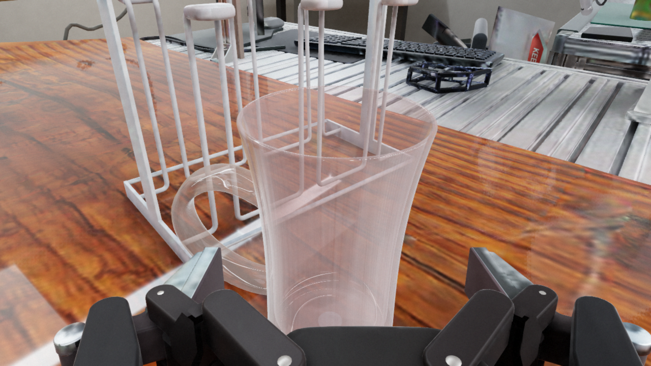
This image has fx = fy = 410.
1. Between the clear cup near (340, 198) and the white cup rack near (119, 69), which is at greater depth? Answer in a sentence.
Depth comparison of the clear cup near (340, 198) and the white cup rack near (119, 69): the farther is the white cup rack.
2. Is point (152, 203) set back farther from the camera than point (496, 316)? (yes/no)
yes
3. Which object has the greater depth, point (59, 100) or point (552, 307)? Answer in a sentence.
Between point (59, 100) and point (552, 307), the more distant from the lens is point (59, 100).
4. What is the depth value of point (583, 194)? Answer in a sentence.
Seen from the camera, point (583, 194) lies at a depth of 37.5 cm.
5. between point (325, 357) and point (58, 357) which is further from camera
Answer in a sentence.
As for point (325, 357) and point (58, 357), the farther away is point (58, 357).
